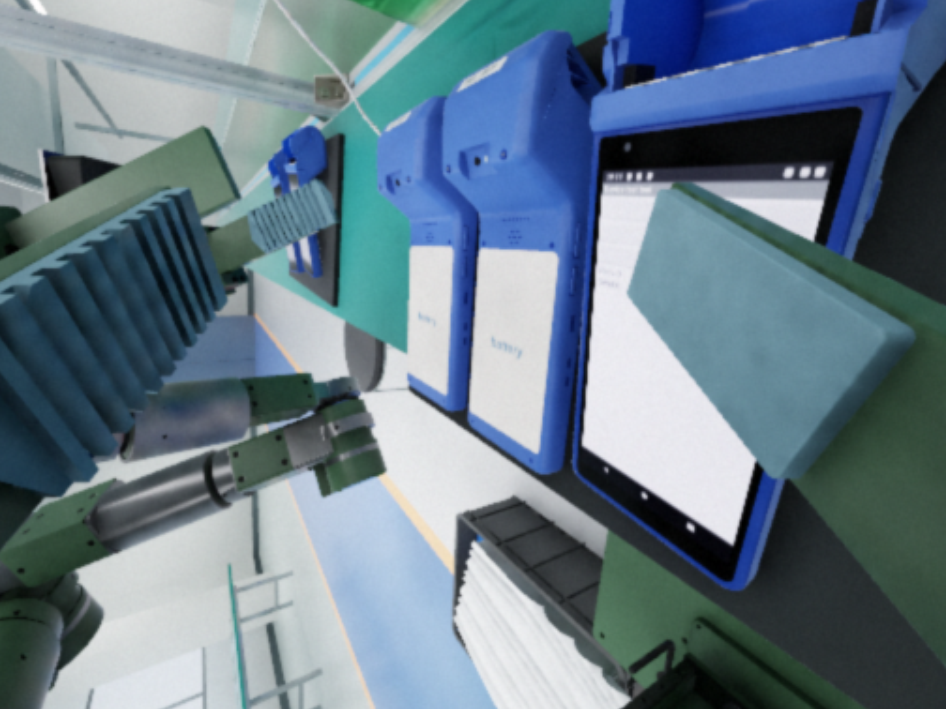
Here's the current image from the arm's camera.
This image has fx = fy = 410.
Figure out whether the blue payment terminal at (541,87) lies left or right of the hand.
Right
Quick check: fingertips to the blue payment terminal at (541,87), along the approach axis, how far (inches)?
5.2 in
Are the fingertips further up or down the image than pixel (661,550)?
Up
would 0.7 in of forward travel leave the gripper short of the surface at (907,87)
Yes
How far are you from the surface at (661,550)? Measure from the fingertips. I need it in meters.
0.192 m
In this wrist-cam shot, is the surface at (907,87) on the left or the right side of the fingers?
Right
